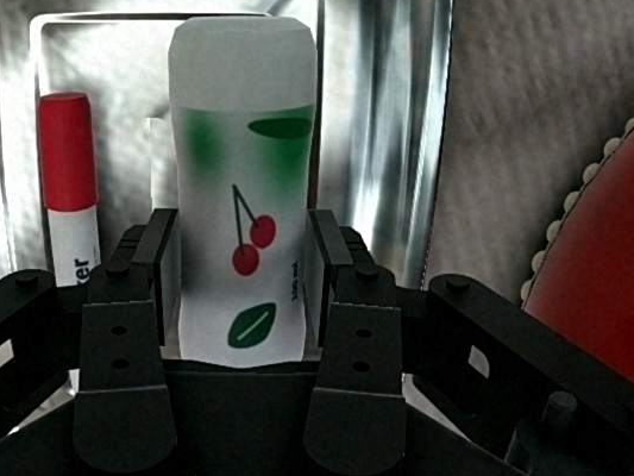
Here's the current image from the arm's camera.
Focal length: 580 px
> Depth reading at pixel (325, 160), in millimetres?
193 mm
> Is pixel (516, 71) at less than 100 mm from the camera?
no
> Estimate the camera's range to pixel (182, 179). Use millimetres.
135 mm
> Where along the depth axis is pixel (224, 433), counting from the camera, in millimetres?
76 mm
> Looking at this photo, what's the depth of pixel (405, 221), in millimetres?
191 mm
